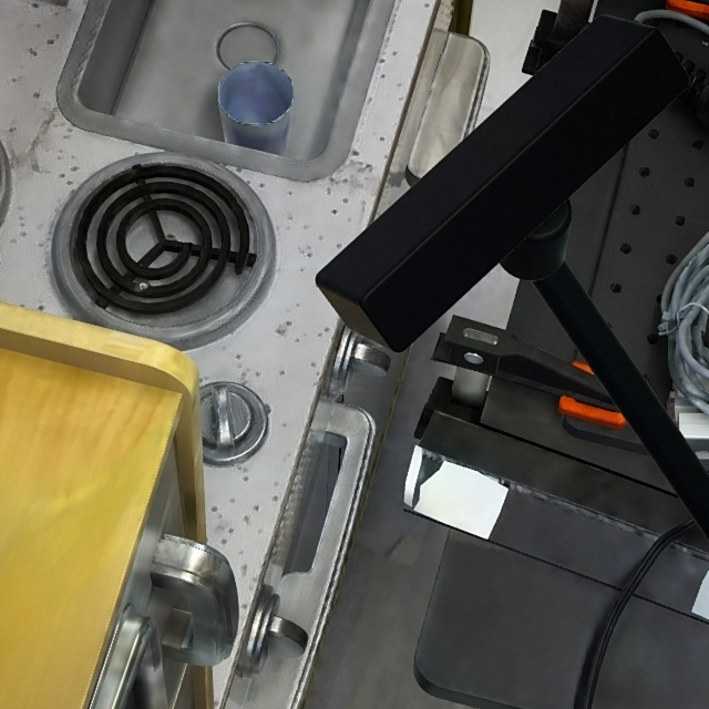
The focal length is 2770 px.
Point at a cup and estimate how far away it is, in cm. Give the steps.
Location: (246, 110)
Edge pixels: (218, 101), (292, 111)
Size in the image = sqrt((292 - 218)^2 + (111 - 101)^2) = 75 px
Physical size ≈ 4.9 cm
Distance = focal length * physical size / size in the image = 2770 * 4.9 / 75 = 181.0 cm
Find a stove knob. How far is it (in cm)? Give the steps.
Location: (228, 424)
Edge pixels: (225, 384), (227, 448)
Size in the image = sqrt((227 - 225)^2 + (448 - 384)^2) = 64 px
Physical size ≈ 3.9 cm
Distance = focal length * physical size / size in the image = 2770 * 3.9 / 64 = 168.8 cm
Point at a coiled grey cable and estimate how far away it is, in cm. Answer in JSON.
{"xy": [686, 287], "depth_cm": 144.6}
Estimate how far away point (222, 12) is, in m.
1.822
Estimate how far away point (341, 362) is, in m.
1.669
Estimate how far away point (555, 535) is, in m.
1.419
